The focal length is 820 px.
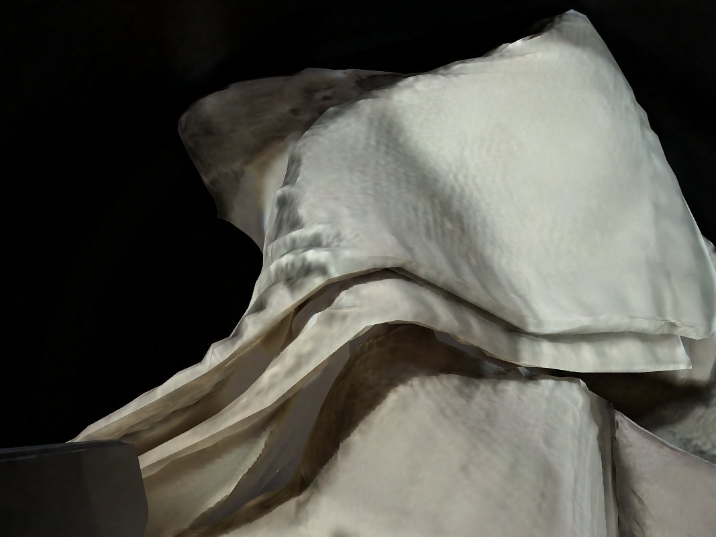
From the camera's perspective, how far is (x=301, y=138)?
6.05 inches

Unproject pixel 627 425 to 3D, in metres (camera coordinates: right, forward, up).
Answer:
(0.054, 0.165, -0.032)

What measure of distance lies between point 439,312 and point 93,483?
0.207 ft

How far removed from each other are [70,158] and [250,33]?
0.048 meters

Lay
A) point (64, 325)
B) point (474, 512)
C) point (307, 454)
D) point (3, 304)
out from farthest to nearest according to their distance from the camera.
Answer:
1. point (64, 325)
2. point (3, 304)
3. point (307, 454)
4. point (474, 512)

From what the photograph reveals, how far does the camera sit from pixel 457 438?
12.7 centimetres

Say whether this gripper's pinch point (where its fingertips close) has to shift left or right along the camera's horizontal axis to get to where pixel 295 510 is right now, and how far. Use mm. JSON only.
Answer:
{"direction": "left", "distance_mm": 22}

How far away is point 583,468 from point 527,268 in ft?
0.123

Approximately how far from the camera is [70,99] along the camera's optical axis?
15.9cm

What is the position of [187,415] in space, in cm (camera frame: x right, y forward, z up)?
(-3.1, 14.9, -2.7)

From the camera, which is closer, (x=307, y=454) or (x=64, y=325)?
(x=307, y=454)

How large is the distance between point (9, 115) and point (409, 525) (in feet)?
0.325

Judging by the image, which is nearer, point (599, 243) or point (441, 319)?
point (441, 319)

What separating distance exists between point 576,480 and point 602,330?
31 mm

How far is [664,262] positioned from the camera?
164 millimetres

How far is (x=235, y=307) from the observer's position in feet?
0.656

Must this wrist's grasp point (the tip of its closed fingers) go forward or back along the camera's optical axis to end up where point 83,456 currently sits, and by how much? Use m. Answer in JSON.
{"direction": "back", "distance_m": 0.019}

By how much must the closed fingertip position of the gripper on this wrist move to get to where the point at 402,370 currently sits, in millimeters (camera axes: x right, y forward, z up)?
(-4, 42, 6)

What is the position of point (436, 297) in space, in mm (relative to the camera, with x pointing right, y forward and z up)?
(12, 128, -4)

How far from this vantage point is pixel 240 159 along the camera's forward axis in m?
0.177

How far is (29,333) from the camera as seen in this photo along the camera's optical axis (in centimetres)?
18.9

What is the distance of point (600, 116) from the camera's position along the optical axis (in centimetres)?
16.7

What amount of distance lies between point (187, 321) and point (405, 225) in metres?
0.085

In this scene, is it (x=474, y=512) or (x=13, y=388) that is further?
(x=13, y=388)

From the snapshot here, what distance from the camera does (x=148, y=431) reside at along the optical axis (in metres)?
0.143

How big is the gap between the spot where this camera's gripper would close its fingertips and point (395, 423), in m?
0.038

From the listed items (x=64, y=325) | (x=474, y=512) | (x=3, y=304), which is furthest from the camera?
(x=64, y=325)
